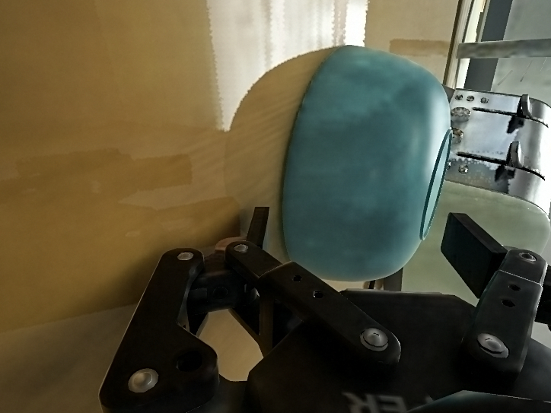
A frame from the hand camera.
1. What depth does the camera see point [527, 223] at (centimeters)? Reply in plain English.
Around 36.2 centimetres.
2. I'm wondering how far the teal bowl located at [375, 117] is from point [58, 41]. Give it in centimeters. Reply in plain English.
Roughly 13.8 centimetres in a straight line.
3. Camera distance of point [434, 331] (centimeters)? Reply in plain English.
8.4 centimetres.
